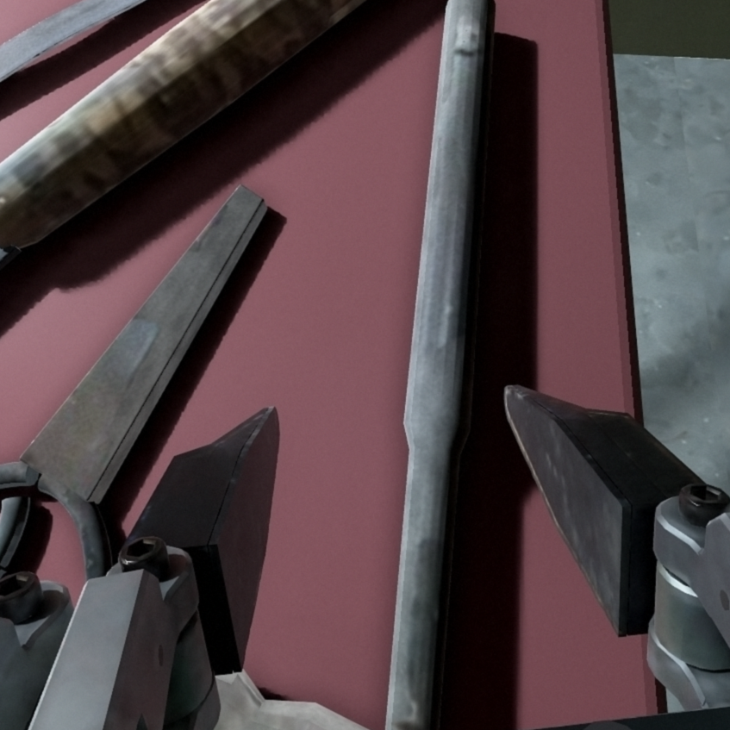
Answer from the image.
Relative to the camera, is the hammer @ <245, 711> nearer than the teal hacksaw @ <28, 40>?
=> yes
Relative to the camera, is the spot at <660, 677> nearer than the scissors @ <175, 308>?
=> yes
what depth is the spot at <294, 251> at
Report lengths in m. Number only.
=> 0.258
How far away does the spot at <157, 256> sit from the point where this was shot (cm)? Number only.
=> 26.0
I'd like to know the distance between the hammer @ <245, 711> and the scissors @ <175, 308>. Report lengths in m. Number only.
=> 0.144
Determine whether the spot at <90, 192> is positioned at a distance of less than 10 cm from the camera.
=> no
